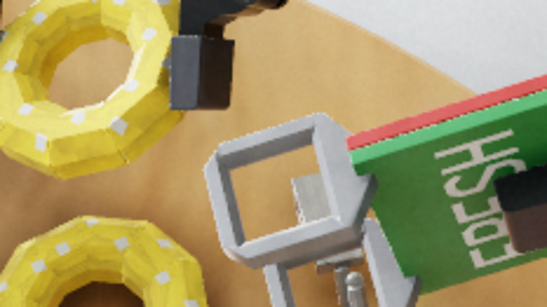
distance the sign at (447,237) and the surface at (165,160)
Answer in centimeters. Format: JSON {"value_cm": 17.7}
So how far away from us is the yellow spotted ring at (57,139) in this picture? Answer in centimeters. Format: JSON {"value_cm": 51.0}
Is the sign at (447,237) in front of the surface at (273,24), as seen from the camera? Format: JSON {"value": true}
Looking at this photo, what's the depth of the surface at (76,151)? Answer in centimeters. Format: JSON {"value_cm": 50.9}
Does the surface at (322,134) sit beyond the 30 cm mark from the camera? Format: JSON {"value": true}
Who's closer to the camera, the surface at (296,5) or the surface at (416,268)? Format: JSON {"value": "surface at (416,268)"}
